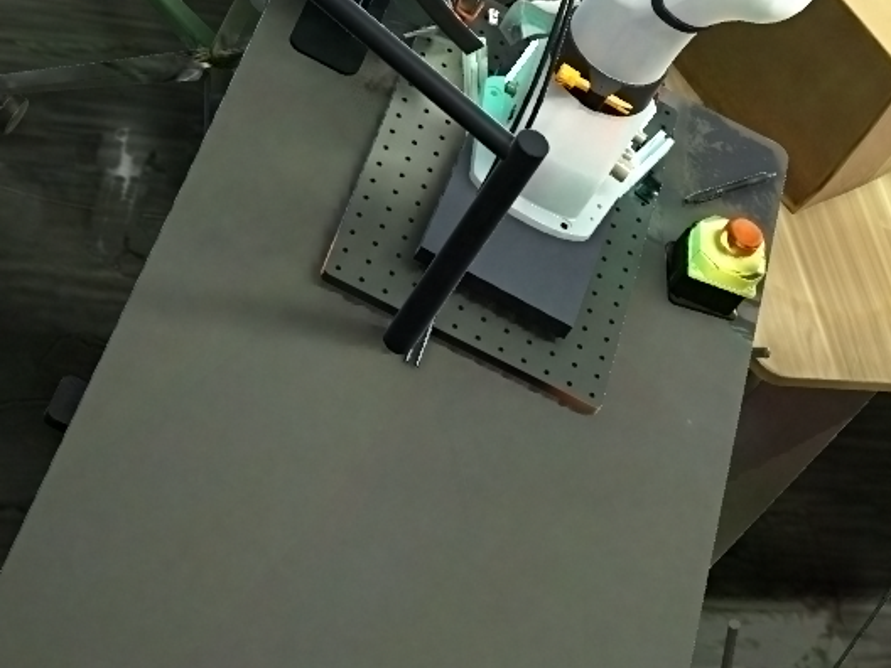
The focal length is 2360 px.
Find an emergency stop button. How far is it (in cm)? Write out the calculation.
Pixel: (724, 269)
Endpoints: (715, 216), (715, 317)
Span in pixels = 317 − 216 = 101 px
True span ≈ 10.6 cm
Depth = focal length × true span / span in pixels = 2360 × 10.6 / 101 = 247.7 cm
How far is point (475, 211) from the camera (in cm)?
212.1
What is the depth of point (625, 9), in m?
2.305
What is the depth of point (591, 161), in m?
2.369
